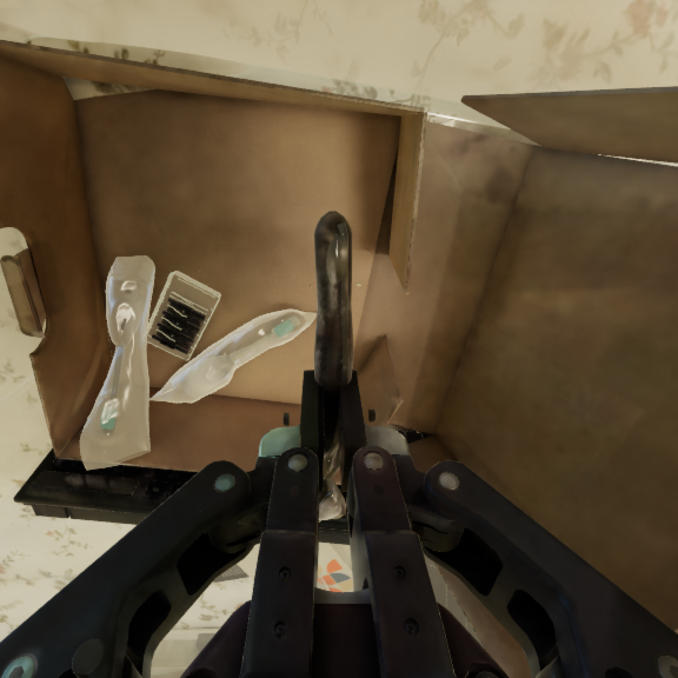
Q: Which side would I find the translucent plastic packet at column 276, row 328 on relative to my fingers, left or right? Use a full sentence.
A: The translucent plastic packet at column 276, row 328 lies to the gripper's left.
Q: Forward gap along the approach axis between gripper tips and the translucent plastic packet at column 276, row 328? Use a full sentence.
A: For the fingertips to be even with the translucent plastic packet at column 276, row 328, the arm must advance 178 millimetres.
